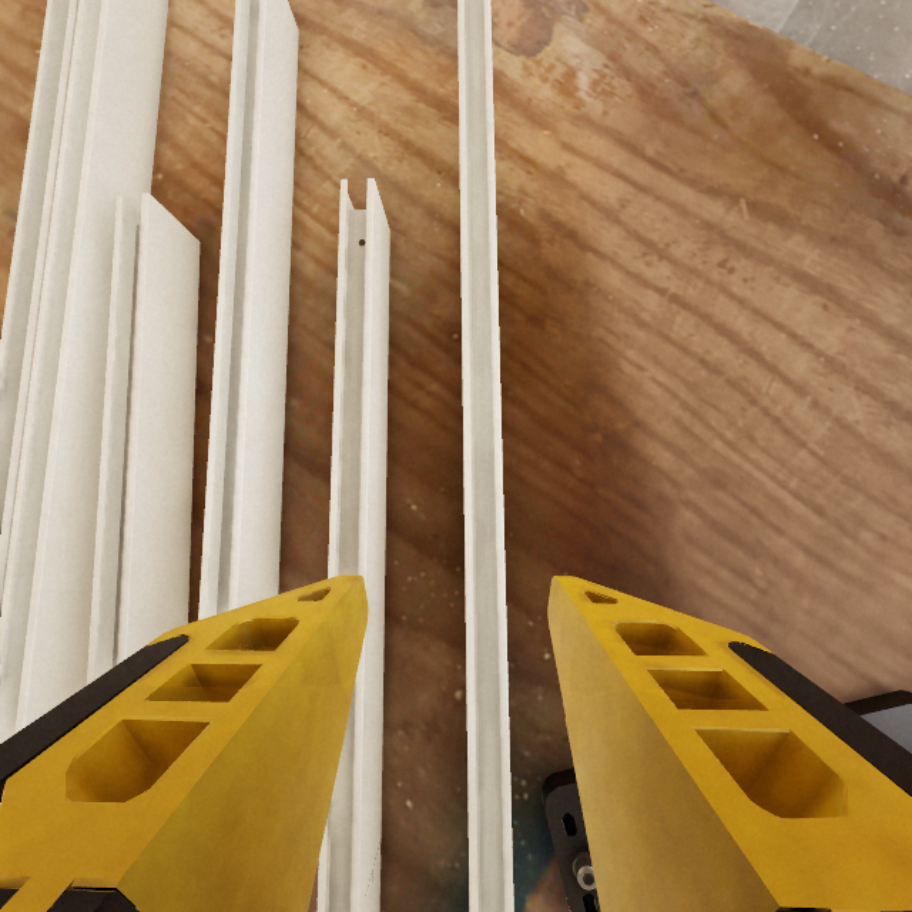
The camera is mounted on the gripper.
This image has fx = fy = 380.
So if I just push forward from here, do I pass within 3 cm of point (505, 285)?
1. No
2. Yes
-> 1
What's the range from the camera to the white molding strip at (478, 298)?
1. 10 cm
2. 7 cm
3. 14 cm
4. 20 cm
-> 4
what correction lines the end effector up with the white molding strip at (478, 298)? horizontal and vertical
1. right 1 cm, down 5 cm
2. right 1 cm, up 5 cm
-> 2
